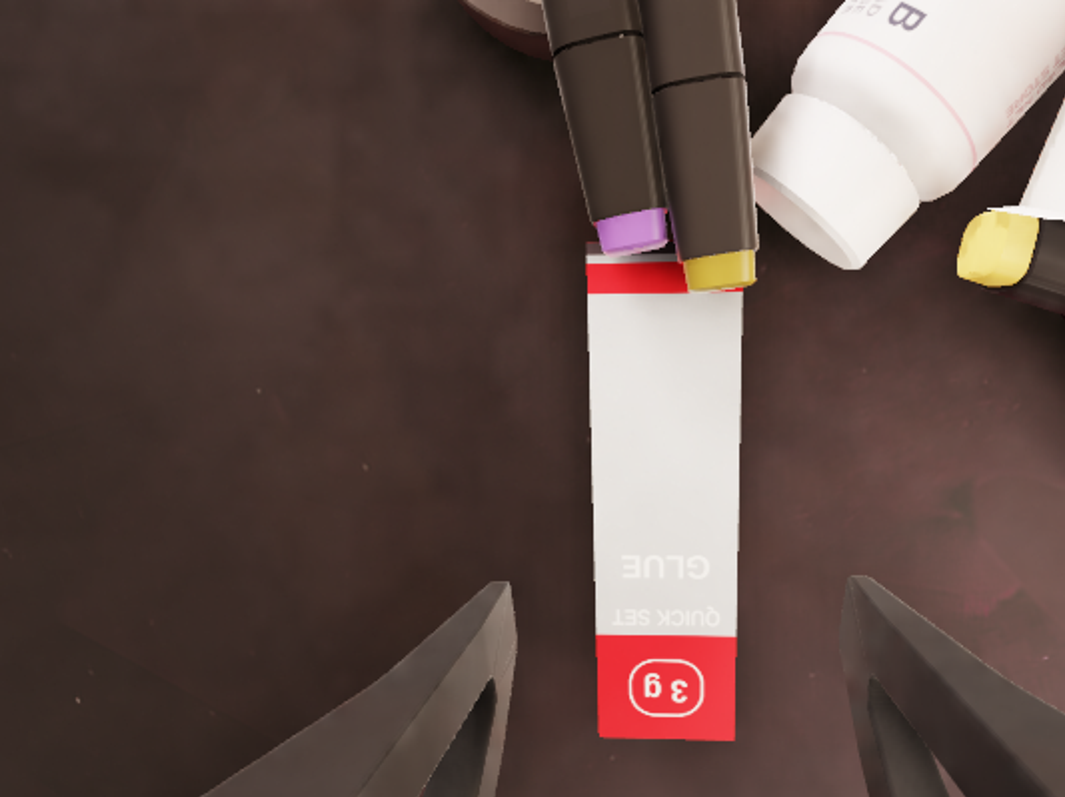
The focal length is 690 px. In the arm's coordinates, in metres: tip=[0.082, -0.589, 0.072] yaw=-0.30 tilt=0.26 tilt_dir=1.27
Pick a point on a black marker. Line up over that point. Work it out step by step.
Black marker: pixel (696, 176)
Going straight down, the gripper lands at: (671, 568)
Error right in the picture ≈ 0.003 m
Error up in the picture ≈ 0.067 m
Picture right, in the arm's axes = (cos(yaw), sin(yaw)) = (cos(-0.30), sin(-0.30)) = (0.955, -0.296)
Picture up, in the arm's axes = (-sin(yaw), cos(yaw)) = (0.296, 0.955)
Move = error right × picture right + error up × picture up = 0.003 × (0.955, -0.296) + 0.067 × (0.296, 0.955) = (0.023, 0.063) m
Target = tip + move = (0.082, -0.589) + (0.023, 0.063) = (0.105, -0.526) m
Distance to move = √(0.023² + 0.063²) = 0.067 m
Lined up before the move (within 0.02 m)? 0.067 ≥ 0.02, so no
